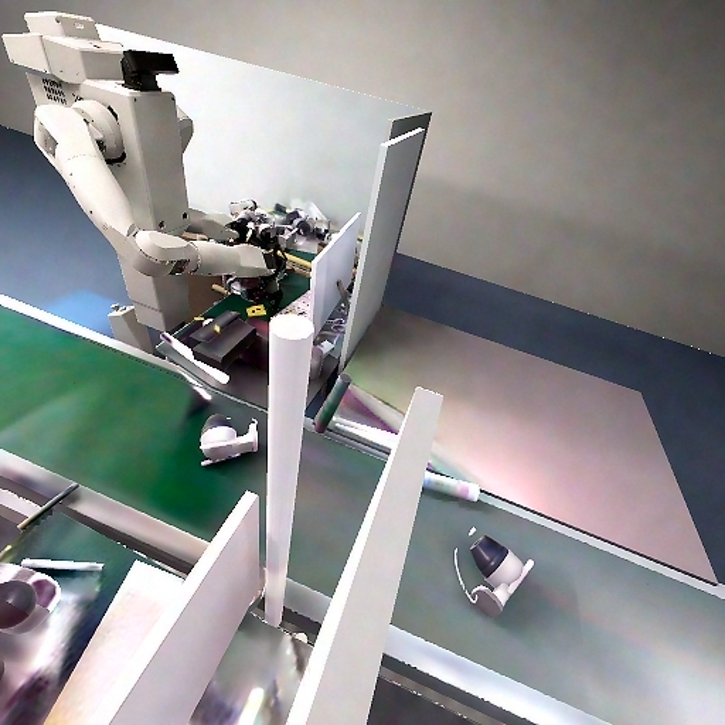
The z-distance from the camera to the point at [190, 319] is 2.65 m.
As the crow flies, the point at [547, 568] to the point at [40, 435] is 1.42 m.
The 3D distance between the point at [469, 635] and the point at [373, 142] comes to 2.23 m.
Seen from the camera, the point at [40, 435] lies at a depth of 0.99 m.
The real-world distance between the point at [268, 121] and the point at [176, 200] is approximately 1.21 m.
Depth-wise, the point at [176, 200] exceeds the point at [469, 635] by 0.50 m.
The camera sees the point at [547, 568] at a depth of 0.97 m.
